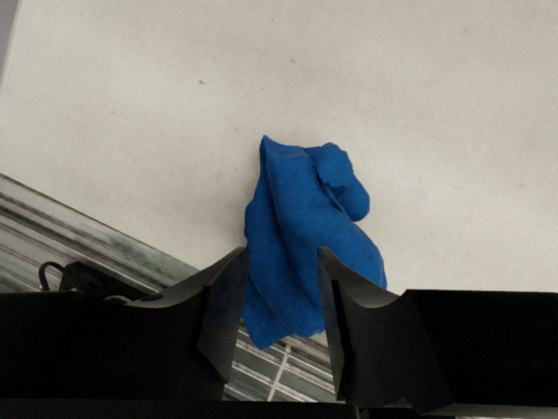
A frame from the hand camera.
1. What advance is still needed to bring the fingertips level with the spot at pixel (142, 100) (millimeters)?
211 millimeters
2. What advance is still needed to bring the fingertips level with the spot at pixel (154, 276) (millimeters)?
76 millimeters
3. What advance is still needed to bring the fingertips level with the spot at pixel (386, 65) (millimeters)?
206 millimeters
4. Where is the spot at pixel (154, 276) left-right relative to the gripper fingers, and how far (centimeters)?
17.2 centimeters left
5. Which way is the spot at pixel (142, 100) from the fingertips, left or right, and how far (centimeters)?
16.9 centimeters left
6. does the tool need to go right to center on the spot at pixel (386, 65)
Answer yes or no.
yes
